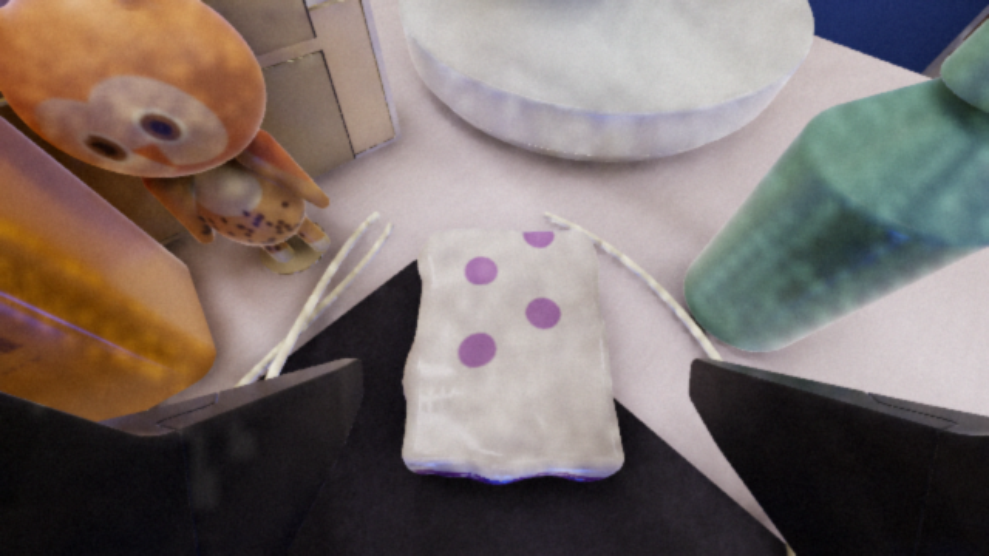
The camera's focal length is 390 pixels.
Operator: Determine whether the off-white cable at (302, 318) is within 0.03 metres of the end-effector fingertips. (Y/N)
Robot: N
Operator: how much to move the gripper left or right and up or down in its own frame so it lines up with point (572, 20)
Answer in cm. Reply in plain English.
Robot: To center point (572, 20) on the tool axis, the gripper moves 2.7 centimetres to the right and 12.7 centimetres up.
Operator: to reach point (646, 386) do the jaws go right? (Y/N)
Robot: Y
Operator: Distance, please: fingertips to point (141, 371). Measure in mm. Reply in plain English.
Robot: The distance from the fingertips to point (141, 371) is 109 millimetres.
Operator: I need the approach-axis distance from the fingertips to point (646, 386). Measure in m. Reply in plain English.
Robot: Measured along the approach axis, the fingertips are short of point (646, 386) by 0.028 metres.
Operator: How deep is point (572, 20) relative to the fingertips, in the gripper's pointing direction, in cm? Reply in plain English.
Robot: In the gripper's forward direction, the gap from the tips to point (572, 20) measures 9.7 centimetres.
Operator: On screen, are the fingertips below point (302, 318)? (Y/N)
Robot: Y.
